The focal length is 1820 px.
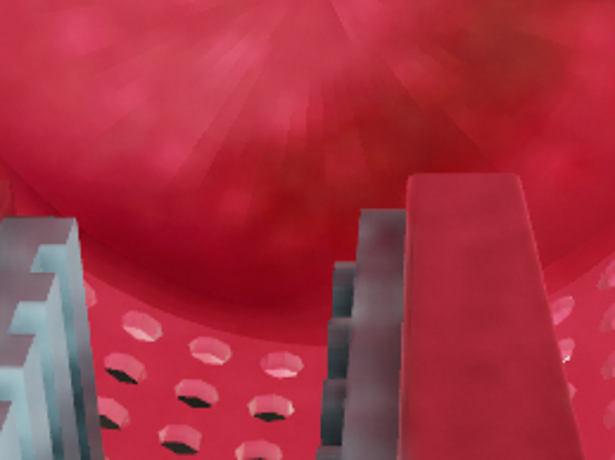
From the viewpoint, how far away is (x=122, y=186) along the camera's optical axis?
0.128 meters

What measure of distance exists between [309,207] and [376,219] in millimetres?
52

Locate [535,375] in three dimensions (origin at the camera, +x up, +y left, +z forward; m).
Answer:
(-0.005, -0.008, 0.064)

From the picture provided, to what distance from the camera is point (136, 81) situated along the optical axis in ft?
0.406

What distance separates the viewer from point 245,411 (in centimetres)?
12.2

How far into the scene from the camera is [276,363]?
5.05 inches

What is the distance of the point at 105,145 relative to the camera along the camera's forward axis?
12.7cm

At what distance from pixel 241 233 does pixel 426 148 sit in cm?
1.5

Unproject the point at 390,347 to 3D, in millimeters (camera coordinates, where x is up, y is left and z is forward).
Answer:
(-4, -3, 68)

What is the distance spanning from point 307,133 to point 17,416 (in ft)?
0.191

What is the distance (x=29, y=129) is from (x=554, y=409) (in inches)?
2.82

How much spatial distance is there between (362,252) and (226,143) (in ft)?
0.174

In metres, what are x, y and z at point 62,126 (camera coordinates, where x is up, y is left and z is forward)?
(0.007, 0.017, 0.126)

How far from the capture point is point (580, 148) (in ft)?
0.399

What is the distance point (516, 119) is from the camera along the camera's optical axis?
12.1cm

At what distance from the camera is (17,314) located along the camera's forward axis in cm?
7.1

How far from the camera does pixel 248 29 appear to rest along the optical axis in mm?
120
